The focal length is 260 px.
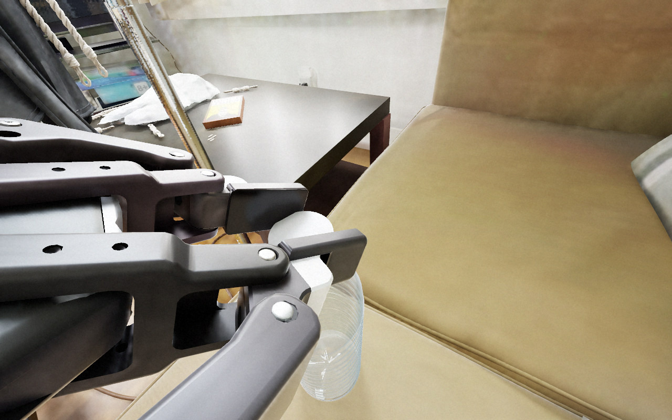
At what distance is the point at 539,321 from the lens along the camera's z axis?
0.926 ft

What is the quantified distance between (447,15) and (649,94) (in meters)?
0.435

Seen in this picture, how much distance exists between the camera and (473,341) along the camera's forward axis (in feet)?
0.929

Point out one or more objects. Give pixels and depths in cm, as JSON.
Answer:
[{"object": "twisted rope", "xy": [70, 59], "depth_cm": 43.7}, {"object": "clothes rack", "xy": [138, 40], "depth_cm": 29.4}, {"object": "yellow book", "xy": [220, 114], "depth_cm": 75.5}]

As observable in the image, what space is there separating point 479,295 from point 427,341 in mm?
95

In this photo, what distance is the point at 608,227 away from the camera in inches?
14.23

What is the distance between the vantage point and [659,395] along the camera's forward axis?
232mm

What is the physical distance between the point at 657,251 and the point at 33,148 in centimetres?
56.4

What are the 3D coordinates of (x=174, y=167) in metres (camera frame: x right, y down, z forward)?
(-0.063, -0.017, 0.100)

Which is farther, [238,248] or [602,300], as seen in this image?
[602,300]

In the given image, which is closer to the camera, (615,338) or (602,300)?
(615,338)

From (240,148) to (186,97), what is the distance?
1.374 ft

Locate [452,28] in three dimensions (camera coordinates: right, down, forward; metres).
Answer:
(0.278, -0.433, 0.611)

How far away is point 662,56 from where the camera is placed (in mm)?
464

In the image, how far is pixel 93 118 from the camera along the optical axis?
87.2 cm

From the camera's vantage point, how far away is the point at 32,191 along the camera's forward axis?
58 millimetres

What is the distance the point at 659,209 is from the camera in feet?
1.211

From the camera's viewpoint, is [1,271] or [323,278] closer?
[1,271]
